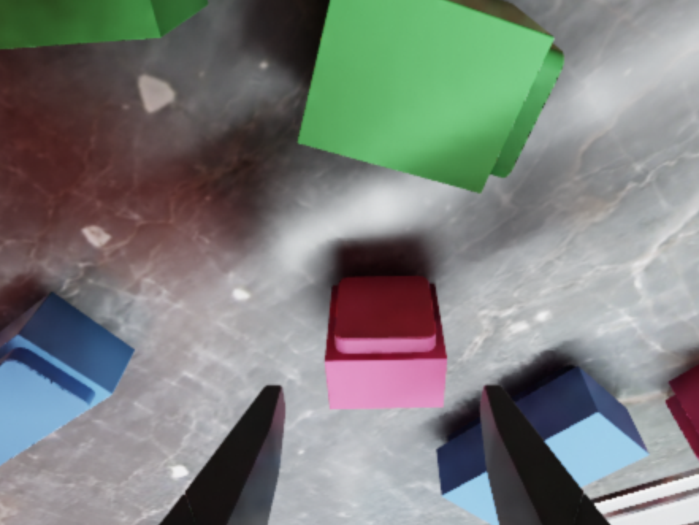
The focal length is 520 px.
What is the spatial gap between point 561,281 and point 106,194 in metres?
0.133

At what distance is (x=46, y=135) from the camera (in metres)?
0.135

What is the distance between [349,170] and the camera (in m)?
0.137

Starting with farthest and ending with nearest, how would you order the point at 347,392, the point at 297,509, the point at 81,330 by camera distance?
the point at 297,509 → the point at 81,330 → the point at 347,392

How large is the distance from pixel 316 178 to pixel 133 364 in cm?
9.7

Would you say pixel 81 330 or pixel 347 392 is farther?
pixel 81 330

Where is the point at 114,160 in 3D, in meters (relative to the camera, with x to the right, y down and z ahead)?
(-0.061, -0.026, 0.138)

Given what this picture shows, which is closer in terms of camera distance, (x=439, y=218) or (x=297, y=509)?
(x=439, y=218)

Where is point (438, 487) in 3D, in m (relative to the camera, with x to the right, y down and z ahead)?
(0.039, 0.097, 0.223)

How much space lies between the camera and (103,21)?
88 millimetres

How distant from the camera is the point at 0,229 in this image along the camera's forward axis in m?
0.152

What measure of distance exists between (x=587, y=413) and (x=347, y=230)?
93mm

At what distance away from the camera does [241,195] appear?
143 mm

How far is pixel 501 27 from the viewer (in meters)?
0.086

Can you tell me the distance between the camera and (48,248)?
0.155 metres

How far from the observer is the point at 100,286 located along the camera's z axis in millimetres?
163

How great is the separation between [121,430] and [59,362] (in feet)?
0.199

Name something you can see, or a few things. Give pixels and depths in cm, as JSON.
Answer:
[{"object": "pink toy brick", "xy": [406, 354], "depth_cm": 13.4}, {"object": "blue long toy brick", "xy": [57, 387], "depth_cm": 15.5}]
